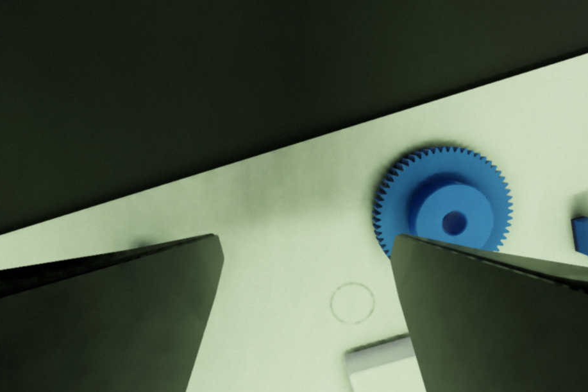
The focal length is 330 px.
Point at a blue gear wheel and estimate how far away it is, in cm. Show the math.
Location: (442, 179)
Edge pixels: (372, 205), (511, 195)
Size in the image = √((511 − 372)² + (205 − 195)²) = 139 px
Real size ≈ 6.1 cm
Depth = focal length × real size / size in the image = 330 × 6.1 / 139 = 14.5 cm
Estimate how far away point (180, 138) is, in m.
0.157
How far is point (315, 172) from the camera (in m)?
0.154
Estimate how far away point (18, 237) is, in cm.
15.8
